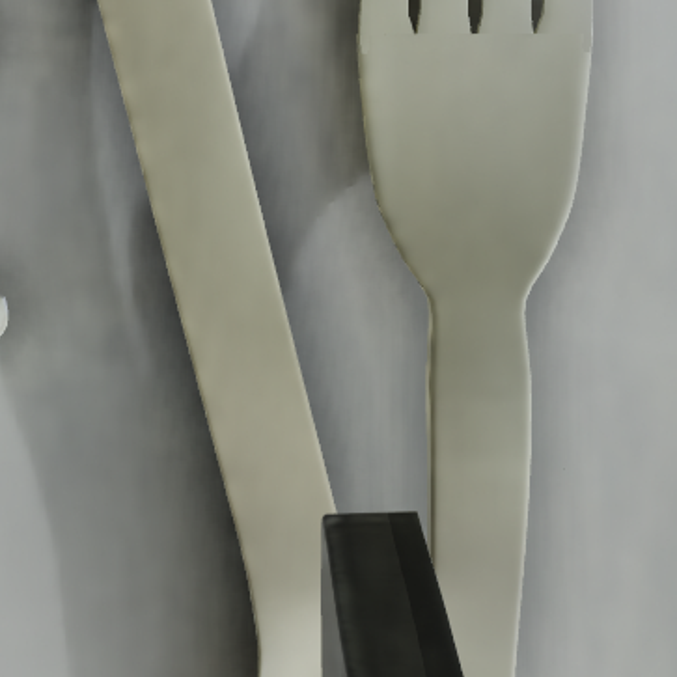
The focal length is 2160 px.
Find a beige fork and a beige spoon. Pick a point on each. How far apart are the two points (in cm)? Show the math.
Beige fork: at (461, 230), depth: about 23.3 cm
Beige spoon: at (168, 120), depth: about 22.7 cm
Offset in the image plane: about 3.3 cm
Depth offset = 23.3 - 22.7 = 0.6 cm
Total distance = sqrt(offset in the image plane^2 + depth offset^2) = sqrt(3.3^2 + 0.6^2) = 3.4 cm
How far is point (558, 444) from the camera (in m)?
0.247
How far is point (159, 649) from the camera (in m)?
0.250
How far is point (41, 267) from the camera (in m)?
0.241
